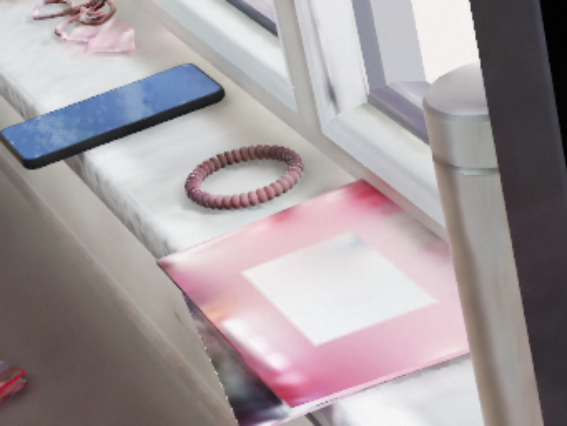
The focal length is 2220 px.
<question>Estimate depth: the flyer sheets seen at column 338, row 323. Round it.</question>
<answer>about 1.3 meters</answer>
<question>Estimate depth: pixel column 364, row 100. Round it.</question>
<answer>about 1.5 meters</answer>
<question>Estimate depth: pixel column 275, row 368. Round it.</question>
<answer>about 1.3 meters</answer>
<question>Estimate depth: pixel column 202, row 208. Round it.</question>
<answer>about 1.5 meters</answer>
